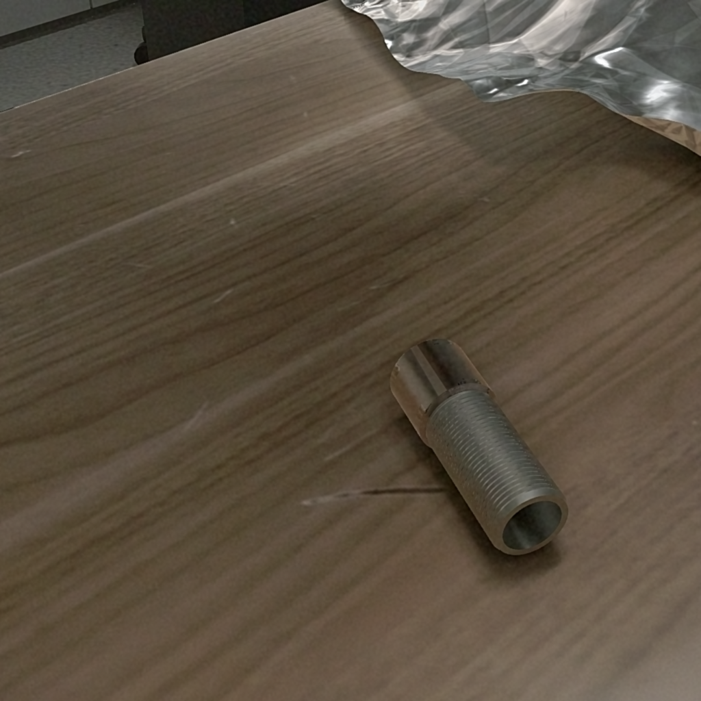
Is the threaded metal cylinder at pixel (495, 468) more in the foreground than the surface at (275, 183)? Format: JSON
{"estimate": true}

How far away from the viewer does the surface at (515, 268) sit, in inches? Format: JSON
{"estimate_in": 15.4}

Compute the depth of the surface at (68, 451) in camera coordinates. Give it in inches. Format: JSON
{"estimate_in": 12.7}

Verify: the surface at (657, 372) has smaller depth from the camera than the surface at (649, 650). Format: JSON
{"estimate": false}

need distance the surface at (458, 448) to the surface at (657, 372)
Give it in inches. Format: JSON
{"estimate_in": 3.3}

